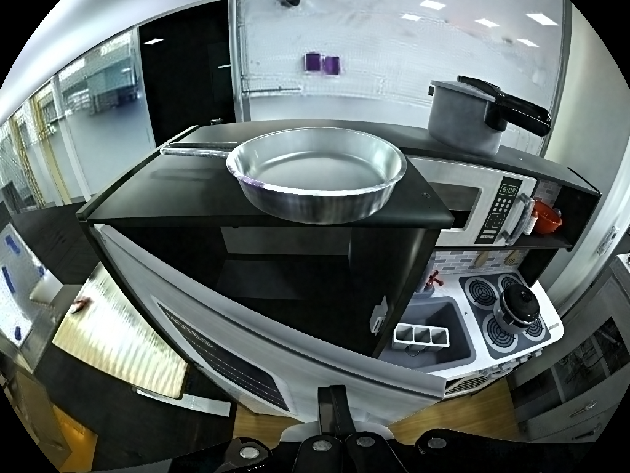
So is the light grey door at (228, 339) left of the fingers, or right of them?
Left, as far as I can tell.

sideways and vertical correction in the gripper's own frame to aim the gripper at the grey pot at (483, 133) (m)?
It's 0.211 metres to the right and 0.228 metres up.

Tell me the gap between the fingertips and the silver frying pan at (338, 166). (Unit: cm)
Estimated at 16.9 centimetres.

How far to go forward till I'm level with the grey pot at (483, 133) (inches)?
4.6 inches more.

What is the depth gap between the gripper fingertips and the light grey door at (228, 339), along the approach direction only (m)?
About 0.026 metres, forward only.

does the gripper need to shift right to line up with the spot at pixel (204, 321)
No.

